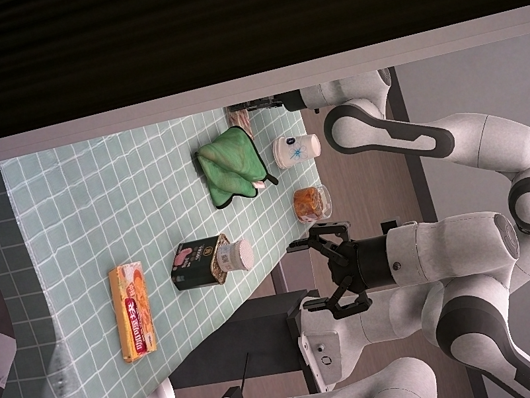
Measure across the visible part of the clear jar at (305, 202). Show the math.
Actual span ≈ 8.1 cm
Edges: (302, 188), (309, 222)
Apparent span = √((309 - 302)² + (222 - 188)²) = 35 px
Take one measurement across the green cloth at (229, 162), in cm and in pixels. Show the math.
Actual span ≈ 14.1 cm
Edges: (216, 138), (249, 197)
Apparent span = √((249 - 216)² + (197 - 138)²) = 68 px
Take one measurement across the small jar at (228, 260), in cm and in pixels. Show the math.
Actual span ≈ 4.7 cm
Edges: (225, 244), (230, 270)
Apparent span = √((230 - 225)² + (270 - 244)²) = 26 px
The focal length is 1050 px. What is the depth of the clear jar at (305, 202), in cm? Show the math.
Distance from the camera = focal length × actual span / apparent span = 1050 × 8.1 / 35 = 243.0 cm
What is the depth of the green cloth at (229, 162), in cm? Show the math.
Distance from the camera = focal length × actual span / apparent span = 1050 × 14.1 / 68 = 217.7 cm
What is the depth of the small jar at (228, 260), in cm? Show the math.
Distance from the camera = focal length × actual span / apparent span = 1050 × 4.7 / 26 = 189.8 cm
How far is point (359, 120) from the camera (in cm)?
207.1
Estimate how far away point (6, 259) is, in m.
1.532
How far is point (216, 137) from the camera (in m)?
2.161
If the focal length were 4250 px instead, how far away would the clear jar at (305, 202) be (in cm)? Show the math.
Distance from the camera = focal length × actual span / apparent span = 4250 × 8.1 / 35 = 983.6 cm
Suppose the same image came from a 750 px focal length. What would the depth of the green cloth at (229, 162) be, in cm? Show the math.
Distance from the camera = focal length × actual span / apparent span = 750 × 14.1 / 68 = 155.5 cm
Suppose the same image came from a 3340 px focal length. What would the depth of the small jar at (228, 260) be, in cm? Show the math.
Distance from the camera = focal length × actual span / apparent span = 3340 × 4.7 / 26 = 603.8 cm
